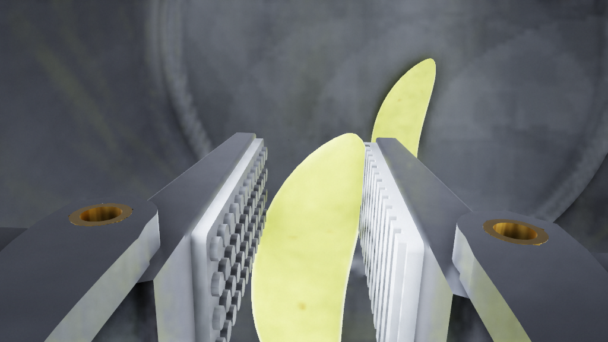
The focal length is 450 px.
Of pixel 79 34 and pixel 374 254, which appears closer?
pixel 374 254

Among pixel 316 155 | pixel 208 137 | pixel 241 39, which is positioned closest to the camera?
pixel 316 155

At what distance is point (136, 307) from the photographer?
4.3cm

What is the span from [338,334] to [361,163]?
52mm

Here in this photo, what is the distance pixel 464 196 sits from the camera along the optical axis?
23.1 centimetres

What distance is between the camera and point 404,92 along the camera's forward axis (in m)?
0.209

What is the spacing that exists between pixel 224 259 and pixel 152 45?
0.186 metres

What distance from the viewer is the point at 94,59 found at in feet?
0.611

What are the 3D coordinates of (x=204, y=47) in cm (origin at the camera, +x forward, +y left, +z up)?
(22.8, 5.0, 6.2)

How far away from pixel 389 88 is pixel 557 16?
7.5 cm

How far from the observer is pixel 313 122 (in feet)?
0.761

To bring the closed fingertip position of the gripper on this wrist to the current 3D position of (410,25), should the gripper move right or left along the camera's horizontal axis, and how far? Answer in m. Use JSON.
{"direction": "right", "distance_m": 0.045}

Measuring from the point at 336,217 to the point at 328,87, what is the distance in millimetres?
128

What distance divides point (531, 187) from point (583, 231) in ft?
0.101

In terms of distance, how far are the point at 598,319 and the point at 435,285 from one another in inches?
0.73

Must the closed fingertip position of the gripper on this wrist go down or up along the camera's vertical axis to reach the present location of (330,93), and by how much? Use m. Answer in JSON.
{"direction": "up", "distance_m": 0.042}

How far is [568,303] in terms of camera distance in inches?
1.29

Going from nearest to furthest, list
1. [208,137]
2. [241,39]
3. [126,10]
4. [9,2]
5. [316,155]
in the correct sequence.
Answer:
[316,155] < [9,2] < [126,10] < [241,39] < [208,137]

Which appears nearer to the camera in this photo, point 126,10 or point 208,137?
point 126,10

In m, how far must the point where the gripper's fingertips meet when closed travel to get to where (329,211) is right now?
0.007

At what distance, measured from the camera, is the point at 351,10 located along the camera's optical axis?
0.673ft

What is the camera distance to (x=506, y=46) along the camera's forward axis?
19.8cm

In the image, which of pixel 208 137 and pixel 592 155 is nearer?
pixel 592 155

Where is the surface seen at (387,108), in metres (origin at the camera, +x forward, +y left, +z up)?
(0.214, -0.040, 0.030)

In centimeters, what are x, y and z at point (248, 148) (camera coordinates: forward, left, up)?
(9.6, 1.2, 0.5)

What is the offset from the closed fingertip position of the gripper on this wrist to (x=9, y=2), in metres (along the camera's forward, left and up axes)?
(0.033, 0.093, 0.056)

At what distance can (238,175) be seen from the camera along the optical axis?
7.8 cm
